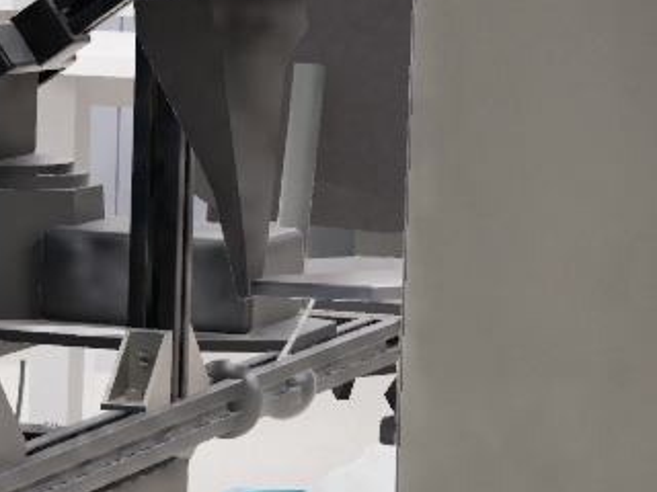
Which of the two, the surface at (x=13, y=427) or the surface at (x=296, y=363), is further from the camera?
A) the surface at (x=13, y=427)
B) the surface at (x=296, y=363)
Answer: B
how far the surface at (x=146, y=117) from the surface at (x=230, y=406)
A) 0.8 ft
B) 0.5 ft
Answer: B
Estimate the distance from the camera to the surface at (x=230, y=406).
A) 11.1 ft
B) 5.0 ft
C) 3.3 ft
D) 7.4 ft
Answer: B
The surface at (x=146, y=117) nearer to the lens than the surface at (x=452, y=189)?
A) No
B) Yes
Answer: A
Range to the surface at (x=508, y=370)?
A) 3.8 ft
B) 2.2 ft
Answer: B
